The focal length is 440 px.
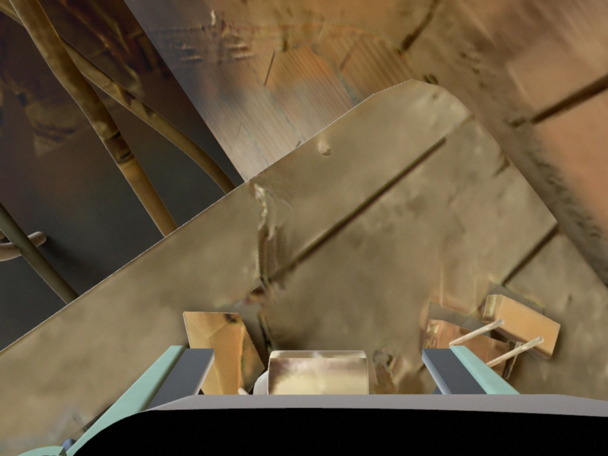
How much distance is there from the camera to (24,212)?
1010 millimetres

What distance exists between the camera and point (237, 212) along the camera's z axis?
258mm

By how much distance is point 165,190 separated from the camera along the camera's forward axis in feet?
3.620

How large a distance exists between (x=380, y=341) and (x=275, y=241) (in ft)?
0.286

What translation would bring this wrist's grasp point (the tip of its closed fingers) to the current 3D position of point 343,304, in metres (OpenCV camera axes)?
(0.020, 0.003, 0.138)

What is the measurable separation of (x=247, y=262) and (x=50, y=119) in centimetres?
104.1

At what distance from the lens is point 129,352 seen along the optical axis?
228 mm

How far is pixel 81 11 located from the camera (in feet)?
3.750

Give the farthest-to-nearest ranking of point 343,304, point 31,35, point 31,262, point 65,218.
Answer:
point 65,218, point 31,262, point 31,35, point 343,304

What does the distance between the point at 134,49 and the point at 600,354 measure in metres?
1.212

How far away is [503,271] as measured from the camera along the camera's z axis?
29.7cm

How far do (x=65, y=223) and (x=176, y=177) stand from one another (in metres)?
0.277

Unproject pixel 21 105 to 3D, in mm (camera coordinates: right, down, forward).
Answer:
(-681, -295, 1057)

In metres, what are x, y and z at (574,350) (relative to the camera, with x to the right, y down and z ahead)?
(0.184, 0.083, 0.298)

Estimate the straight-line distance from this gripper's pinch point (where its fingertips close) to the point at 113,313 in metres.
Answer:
0.147

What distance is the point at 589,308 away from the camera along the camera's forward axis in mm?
309

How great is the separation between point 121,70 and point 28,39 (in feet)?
0.743

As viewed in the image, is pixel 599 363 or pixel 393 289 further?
pixel 599 363

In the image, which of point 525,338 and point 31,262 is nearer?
point 525,338

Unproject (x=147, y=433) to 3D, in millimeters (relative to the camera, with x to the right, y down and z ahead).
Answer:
(-8, 10, 22)

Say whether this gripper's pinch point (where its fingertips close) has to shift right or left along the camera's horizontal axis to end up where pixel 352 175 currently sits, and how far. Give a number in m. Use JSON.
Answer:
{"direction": "right", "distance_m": 0.027}

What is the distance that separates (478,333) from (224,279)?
142 mm

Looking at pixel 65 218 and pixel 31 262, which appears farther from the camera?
pixel 65 218

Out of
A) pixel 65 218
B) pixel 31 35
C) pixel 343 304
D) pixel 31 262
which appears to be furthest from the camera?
pixel 65 218

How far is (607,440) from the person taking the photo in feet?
0.074

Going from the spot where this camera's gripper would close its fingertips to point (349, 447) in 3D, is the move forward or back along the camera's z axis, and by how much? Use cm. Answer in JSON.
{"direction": "back", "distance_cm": 10.3}

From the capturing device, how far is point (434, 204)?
0.963ft
